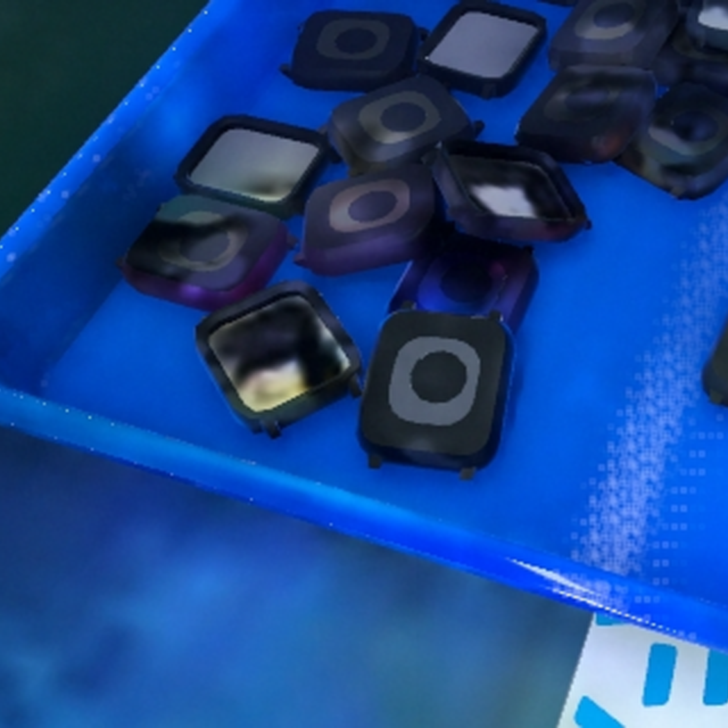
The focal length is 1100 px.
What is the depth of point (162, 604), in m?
0.263
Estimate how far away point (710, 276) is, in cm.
31.6
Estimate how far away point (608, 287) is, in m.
0.315
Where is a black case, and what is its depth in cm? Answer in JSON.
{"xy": [613, 112], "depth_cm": 33.8}
